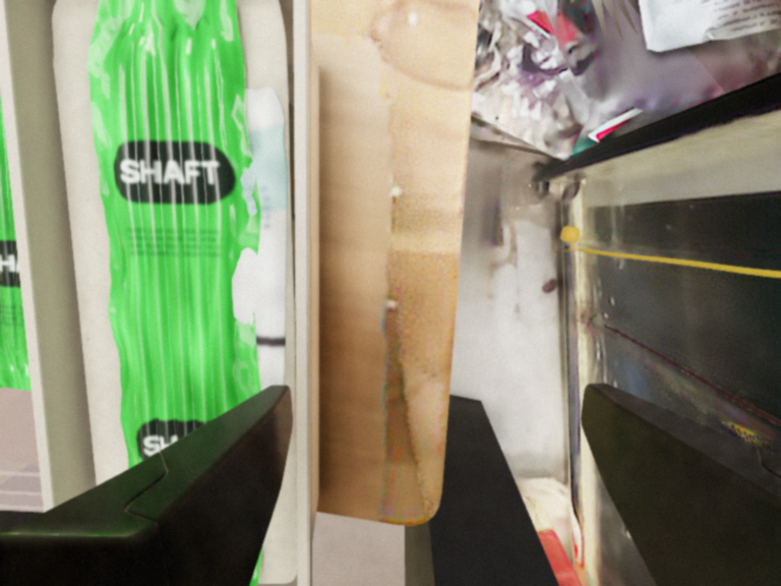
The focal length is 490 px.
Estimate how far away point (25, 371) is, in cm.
26.4
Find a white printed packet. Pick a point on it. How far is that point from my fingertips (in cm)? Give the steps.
Where the fingertips would meet: at (437, 407), depth ≈ 10.8 cm
White printed packet: at (250, 276), depth ≈ 20.3 cm
Ahead = object depth - fingertip depth = 20.3 - 10.8 = 9.5 cm
Right of the fingertips ≈ -6.8 cm
Down from the fingertips ≈ -3.2 cm
Distance = √(ahead² + right² + down²) = √(9.5² + (-6.8)² + (-3.2)²) = 12.1 cm
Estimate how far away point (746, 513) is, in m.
0.06
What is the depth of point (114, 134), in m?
0.19
